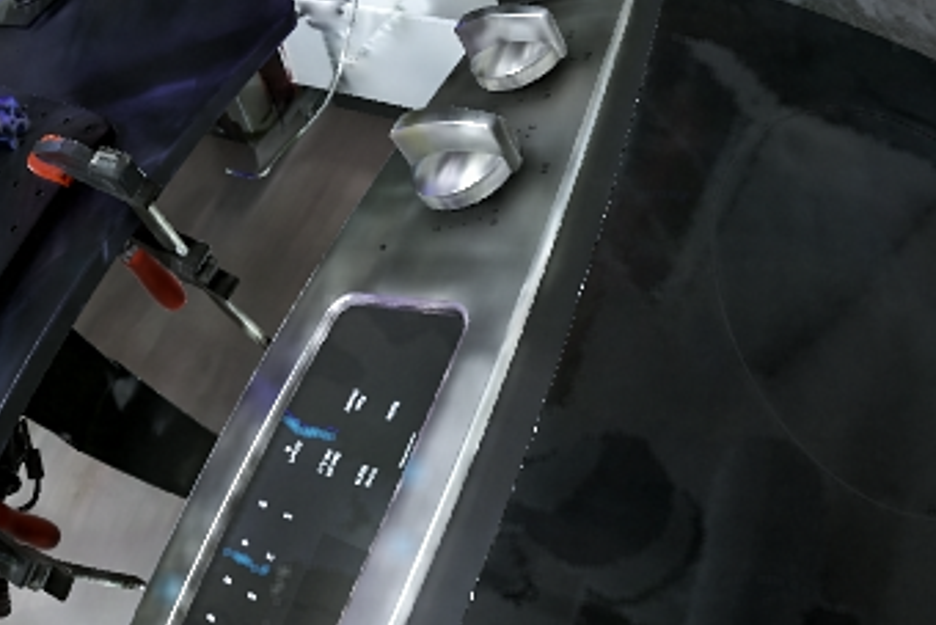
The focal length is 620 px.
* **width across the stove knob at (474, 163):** 4.9 centimetres
